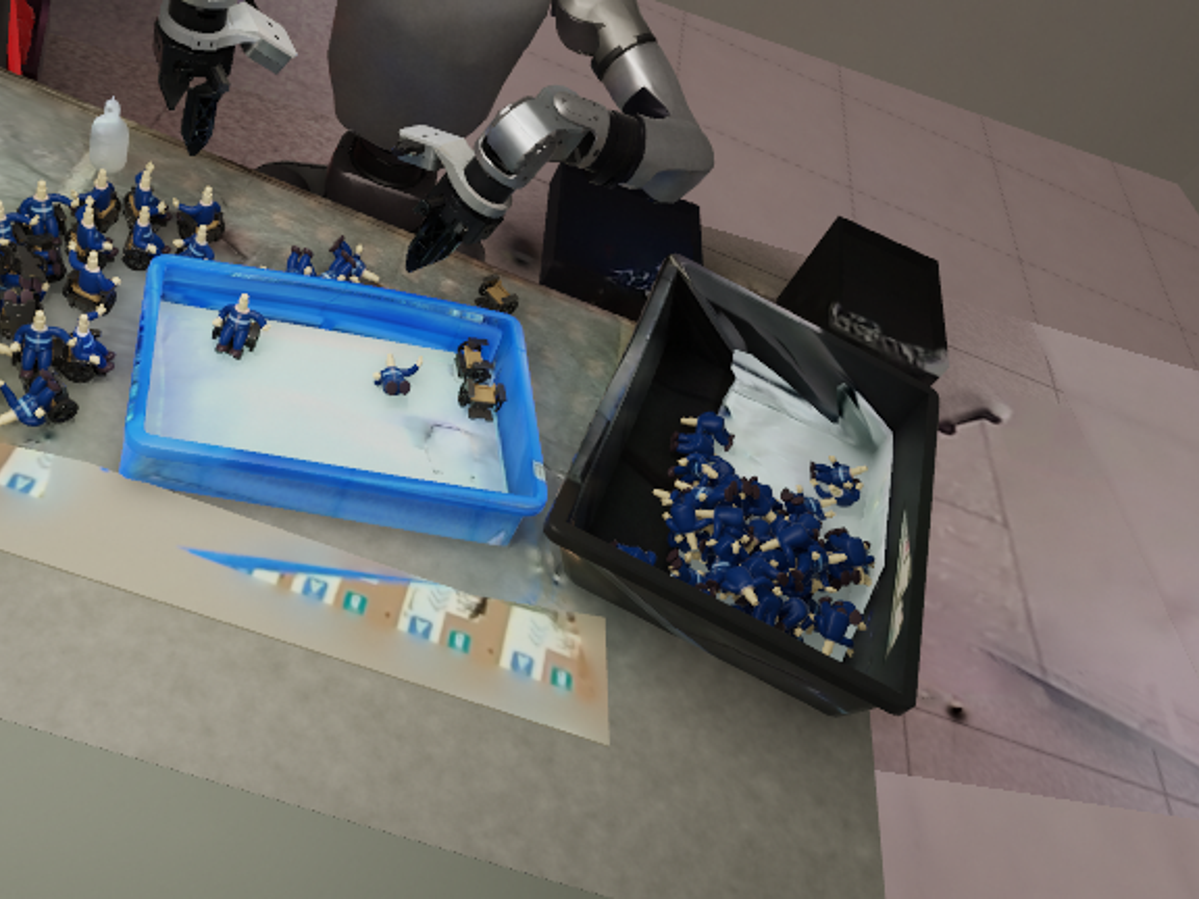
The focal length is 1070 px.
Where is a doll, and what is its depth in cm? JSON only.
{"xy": [84, 361], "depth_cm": 92.5}
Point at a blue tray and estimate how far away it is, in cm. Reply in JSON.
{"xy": [188, 273], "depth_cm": 100.7}
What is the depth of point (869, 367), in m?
1.185
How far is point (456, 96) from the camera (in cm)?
115.7
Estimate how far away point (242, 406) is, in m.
0.986
